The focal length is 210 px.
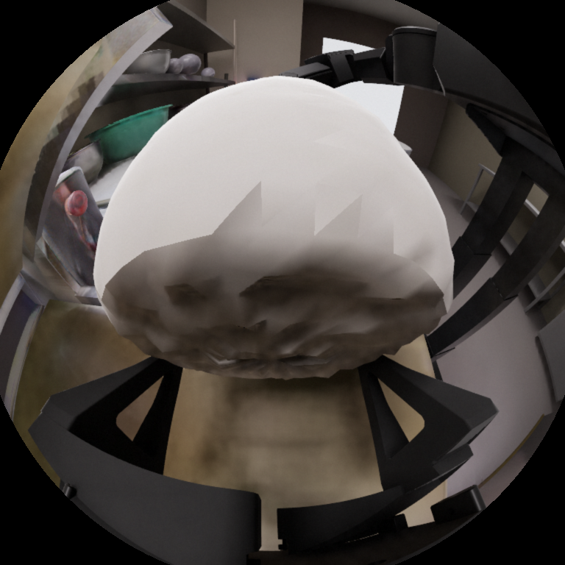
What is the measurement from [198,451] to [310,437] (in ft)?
0.34

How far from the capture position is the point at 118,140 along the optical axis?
0.42m

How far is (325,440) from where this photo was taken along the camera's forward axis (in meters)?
0.15

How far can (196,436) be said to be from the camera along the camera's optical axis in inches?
5.77

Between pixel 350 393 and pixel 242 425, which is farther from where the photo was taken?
pixel 350 393

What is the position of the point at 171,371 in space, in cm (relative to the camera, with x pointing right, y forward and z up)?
(-5.7, 9.1, -4.6)

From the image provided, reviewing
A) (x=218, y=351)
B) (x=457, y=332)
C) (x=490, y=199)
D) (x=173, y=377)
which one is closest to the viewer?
(x=218, y=351)

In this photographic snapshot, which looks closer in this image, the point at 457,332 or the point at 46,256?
the point at 46,256

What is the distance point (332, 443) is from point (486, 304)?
0.31m

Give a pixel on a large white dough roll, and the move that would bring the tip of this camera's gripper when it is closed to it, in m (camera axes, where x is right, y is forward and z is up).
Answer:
[319, 201], offset (0.012, -0.077, 0.053)

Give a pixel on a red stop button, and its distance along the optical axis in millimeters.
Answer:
[79, 196], 177 millimeters

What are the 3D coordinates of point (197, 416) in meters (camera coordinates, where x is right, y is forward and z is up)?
(-0.081, 0.160, -0.127)

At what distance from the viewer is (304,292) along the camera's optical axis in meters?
0.04

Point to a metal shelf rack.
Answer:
(188,79)

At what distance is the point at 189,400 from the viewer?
16.8cm

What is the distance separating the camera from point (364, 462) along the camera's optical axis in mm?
133

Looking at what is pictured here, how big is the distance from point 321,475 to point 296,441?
0.04 meters

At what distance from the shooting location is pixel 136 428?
0.14 m

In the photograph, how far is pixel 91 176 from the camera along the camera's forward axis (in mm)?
378
